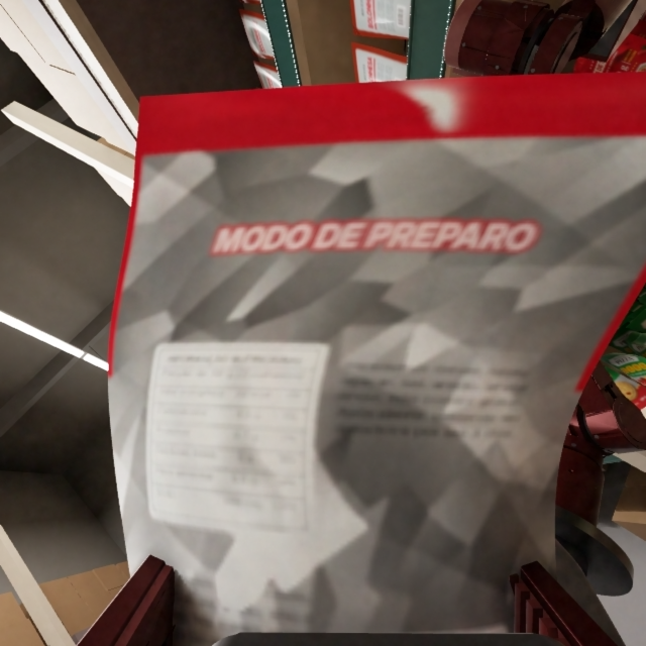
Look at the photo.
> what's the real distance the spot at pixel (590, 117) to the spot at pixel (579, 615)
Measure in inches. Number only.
3.9
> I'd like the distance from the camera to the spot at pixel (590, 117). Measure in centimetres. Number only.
7.3
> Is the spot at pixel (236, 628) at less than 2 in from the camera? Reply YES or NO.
NO
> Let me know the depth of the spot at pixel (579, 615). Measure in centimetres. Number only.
6.2
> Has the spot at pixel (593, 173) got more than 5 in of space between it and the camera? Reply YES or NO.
NO
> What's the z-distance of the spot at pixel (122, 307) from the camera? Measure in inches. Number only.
3.3
